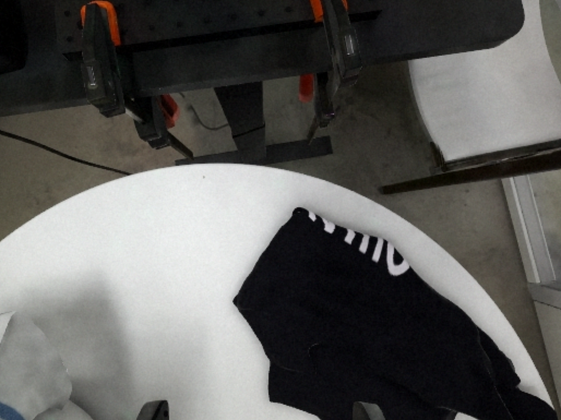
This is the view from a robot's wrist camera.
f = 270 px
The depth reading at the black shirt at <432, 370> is 32.9 centimeters.
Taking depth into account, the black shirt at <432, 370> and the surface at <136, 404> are 35.9 centimeters apart.
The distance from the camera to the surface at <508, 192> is 111.5 centimeters.
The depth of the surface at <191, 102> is 103.8 centimeters.
